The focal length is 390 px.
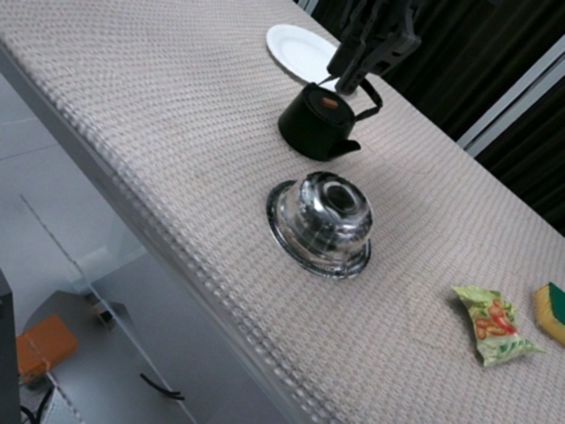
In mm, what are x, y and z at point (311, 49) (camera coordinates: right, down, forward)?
(52, -294, 704)

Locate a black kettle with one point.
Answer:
[332, 145]

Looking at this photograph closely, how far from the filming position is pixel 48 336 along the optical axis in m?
0.818

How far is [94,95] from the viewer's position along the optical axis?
39.3 cm

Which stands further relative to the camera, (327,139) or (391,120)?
(391,120)

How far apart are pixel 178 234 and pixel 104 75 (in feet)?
0.700

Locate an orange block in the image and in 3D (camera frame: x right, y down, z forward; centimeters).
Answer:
(47, 347), at (-48.8, 28.1, 80.6)

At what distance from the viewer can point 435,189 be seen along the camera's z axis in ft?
1.956

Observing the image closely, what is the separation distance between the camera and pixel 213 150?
42.0cm

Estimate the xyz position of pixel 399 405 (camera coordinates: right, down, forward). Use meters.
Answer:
(0.099, 0.164, 0.329)

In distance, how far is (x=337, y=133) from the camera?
47.4cm

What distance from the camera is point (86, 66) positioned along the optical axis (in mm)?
415

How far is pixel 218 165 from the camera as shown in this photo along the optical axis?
1.339 feet

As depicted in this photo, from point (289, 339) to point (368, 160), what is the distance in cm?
32.1

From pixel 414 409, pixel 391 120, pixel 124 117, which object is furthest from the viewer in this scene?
pixel 391 120

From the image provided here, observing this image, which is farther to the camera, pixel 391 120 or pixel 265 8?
pixel 265 8

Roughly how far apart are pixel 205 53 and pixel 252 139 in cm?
16.7

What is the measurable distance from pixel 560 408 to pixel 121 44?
0.644 meters

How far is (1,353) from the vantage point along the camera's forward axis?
31.5 cm
